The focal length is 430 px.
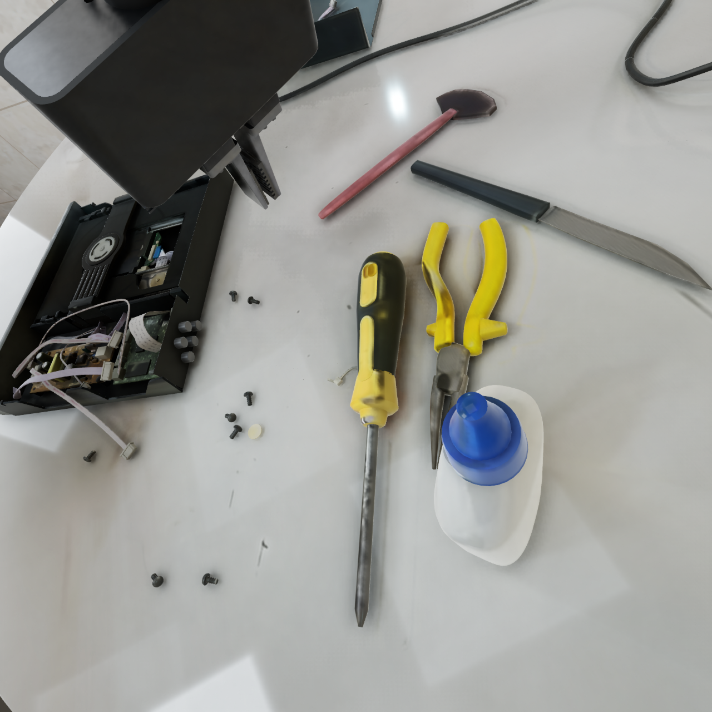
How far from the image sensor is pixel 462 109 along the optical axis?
35.5 cm

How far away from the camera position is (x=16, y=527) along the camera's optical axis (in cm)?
31.8

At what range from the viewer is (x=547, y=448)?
21.6cm

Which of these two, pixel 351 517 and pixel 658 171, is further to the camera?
pixel 658 171

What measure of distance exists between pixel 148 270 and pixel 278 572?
286 mm

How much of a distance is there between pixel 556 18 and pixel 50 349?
54.6 centimetres

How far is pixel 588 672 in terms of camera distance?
172 mm

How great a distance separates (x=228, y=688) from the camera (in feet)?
0.709

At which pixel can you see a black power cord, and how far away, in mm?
(499, 10), 404 mm

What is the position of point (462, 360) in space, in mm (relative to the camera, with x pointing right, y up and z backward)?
(60, -2, -243)

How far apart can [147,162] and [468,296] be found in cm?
19.5

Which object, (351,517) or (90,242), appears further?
(90,242)

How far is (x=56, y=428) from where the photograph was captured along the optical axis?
354 millimetres

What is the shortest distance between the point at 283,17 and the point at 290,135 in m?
0.224

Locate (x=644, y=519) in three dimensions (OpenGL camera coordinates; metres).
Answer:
(0.127, -0.072, -0.189)

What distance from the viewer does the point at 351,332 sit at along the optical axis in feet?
0.963

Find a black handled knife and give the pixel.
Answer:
(504, 199)

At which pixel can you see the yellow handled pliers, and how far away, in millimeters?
(453, 373), 240 millimeters

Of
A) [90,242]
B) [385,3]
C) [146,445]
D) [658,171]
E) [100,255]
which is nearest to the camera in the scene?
[658,171]

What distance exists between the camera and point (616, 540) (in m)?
0.189
